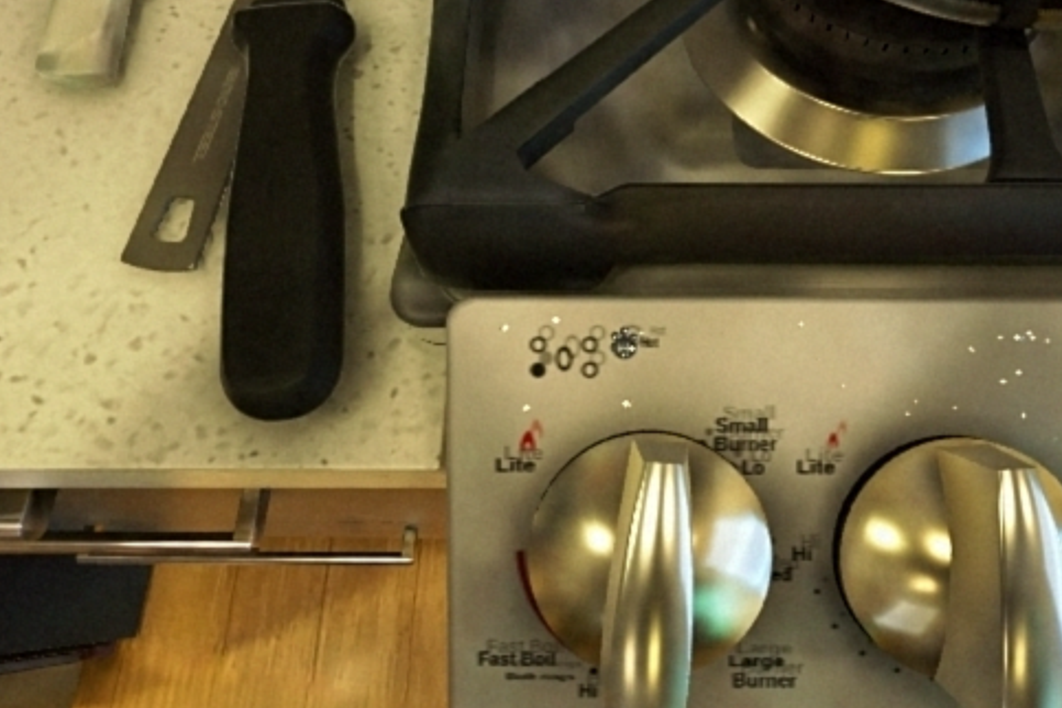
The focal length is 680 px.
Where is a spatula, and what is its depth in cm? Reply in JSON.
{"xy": [75, 3], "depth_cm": 21.2}
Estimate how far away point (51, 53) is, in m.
0.21
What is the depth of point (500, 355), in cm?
15.6
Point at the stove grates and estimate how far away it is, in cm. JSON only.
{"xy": [451, 190], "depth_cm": 15.2}
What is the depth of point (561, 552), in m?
0.14
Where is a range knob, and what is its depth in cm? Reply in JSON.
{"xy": [662, 506], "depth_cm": 12.2}
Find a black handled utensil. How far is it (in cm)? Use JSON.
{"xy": [313, 36], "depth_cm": 20.0}
